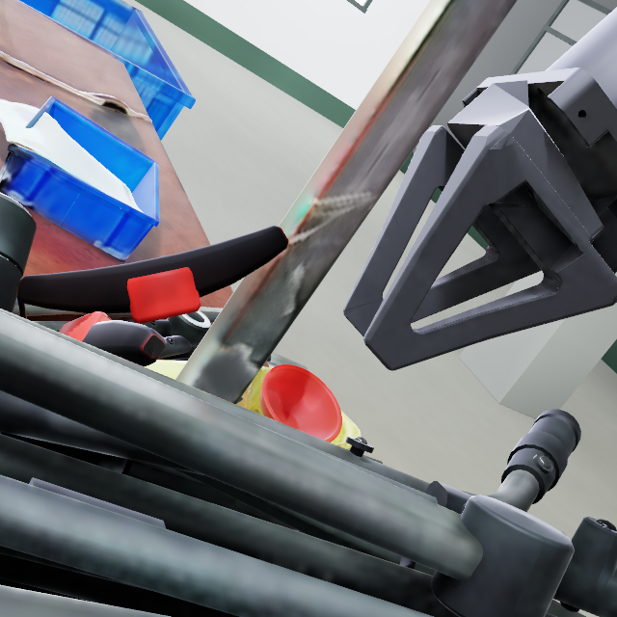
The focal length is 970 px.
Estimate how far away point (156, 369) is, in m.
0.958
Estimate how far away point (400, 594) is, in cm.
36.4
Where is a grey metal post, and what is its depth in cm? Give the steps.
Position in the image: (223, 375)
Endpoints: (316, 169), (372, 208)
Apparent size = √((372 - 316)² + (208 - 169)²) = 68 px
Actual size ≈ 4.3 cm
Depth = focal length · actual size / apparent size = 970 · 4.3 / 68 = 61.3 cm
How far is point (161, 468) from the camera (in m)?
0.562
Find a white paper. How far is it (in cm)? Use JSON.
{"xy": [13, 116], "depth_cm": 144.1}
